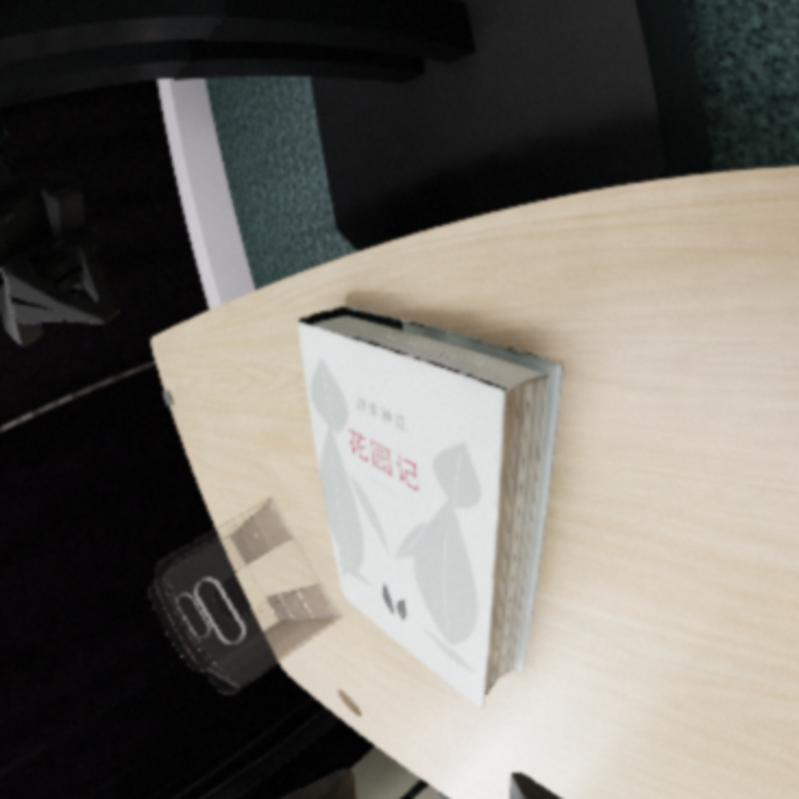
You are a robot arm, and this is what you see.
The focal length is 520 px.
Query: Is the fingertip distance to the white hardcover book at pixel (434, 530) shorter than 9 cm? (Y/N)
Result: N.
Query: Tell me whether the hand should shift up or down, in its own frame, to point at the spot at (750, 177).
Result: Up.
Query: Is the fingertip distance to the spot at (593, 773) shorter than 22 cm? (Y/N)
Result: N.
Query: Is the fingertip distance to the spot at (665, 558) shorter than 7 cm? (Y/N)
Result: N.
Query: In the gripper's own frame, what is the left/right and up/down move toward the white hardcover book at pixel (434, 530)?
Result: 0.4 cm left, 4.6 cm up.
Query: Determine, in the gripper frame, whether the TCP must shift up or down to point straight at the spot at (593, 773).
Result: Down.
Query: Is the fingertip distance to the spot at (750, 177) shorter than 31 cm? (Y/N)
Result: Y.
